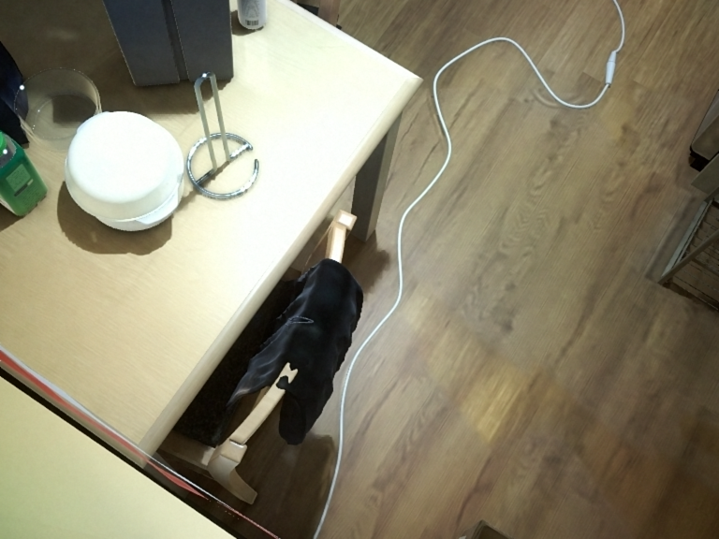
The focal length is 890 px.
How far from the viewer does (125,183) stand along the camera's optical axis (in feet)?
4.840

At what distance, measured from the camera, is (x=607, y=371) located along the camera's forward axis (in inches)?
93.86

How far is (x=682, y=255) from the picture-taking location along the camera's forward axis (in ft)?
8.111

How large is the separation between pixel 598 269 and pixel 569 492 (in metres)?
0.626

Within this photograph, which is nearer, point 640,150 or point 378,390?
point 378,390

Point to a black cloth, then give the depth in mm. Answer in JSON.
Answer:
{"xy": [309, 347], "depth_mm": 1434}

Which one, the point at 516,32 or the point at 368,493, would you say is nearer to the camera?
the point at 368,493

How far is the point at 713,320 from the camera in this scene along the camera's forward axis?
2.455 m

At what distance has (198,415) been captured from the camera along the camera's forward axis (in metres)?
1.782

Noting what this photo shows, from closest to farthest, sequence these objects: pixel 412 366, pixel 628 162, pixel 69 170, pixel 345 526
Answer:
pixel 69 170
pixel 345 526
pixel 412 366
pixel 628 162

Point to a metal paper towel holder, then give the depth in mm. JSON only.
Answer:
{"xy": [216, 96], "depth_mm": 1431}

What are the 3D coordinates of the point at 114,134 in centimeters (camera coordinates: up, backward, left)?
(22.9, -150.0, 41.5)

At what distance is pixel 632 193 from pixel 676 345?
461 mm

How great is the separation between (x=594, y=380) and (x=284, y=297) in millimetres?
1018

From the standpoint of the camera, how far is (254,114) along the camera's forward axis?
5.558 feet

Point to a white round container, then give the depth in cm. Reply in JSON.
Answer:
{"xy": [102, 172], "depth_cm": 147.7}

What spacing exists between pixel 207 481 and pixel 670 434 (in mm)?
1213

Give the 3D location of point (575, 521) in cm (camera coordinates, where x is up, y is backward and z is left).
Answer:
(-64.0, -224.6, -54.7)

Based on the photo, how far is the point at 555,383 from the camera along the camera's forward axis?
7.754ft

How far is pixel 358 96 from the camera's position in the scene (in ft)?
5.653
